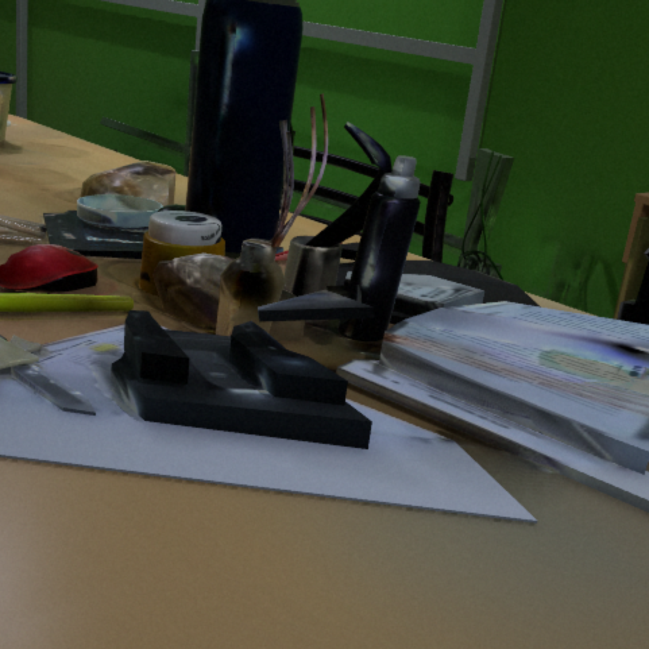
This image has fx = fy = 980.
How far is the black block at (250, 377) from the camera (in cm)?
70.5
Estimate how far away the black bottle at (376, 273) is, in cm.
86.2
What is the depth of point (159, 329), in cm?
70.0
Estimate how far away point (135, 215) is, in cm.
111.8
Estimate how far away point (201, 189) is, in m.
0.970
